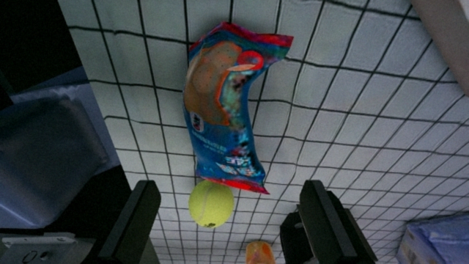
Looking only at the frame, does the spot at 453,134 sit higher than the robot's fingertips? yes
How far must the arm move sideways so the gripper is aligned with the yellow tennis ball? left: 0.8 inches
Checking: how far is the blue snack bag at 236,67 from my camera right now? 5.1 inches
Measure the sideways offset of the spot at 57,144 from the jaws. left: 13.2 inches
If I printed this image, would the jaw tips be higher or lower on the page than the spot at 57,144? lower
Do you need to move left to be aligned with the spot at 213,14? yes
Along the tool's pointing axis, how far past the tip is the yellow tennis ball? 2.4 inches
